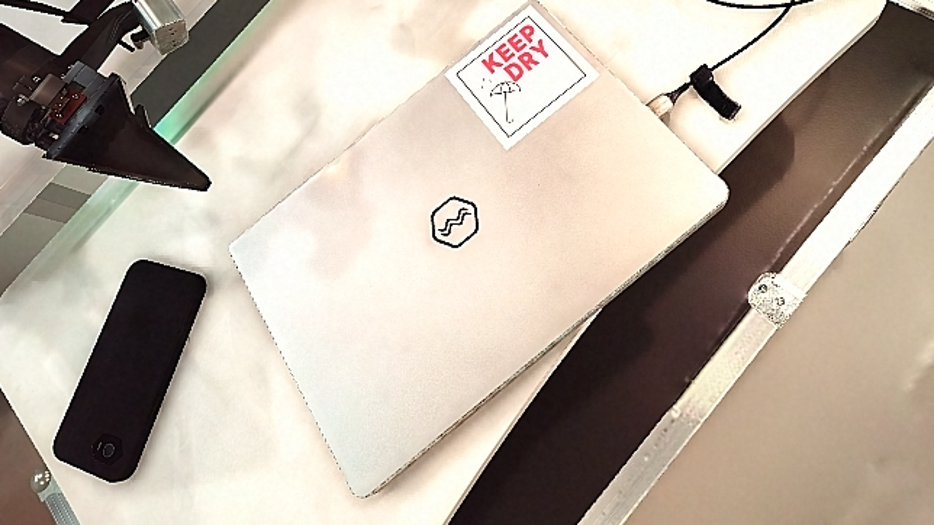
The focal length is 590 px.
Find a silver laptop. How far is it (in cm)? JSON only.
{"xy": [495, 228], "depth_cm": 42.4}
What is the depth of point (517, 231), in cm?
41.9
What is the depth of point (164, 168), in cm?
38.2
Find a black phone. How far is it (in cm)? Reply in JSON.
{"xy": [121, 392], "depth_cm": 47.1}
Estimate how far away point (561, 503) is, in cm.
54.3
